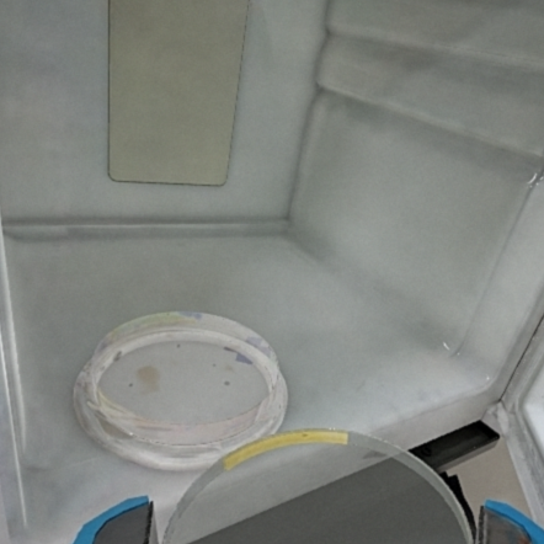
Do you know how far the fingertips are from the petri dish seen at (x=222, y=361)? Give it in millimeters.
Approximately 132 mm
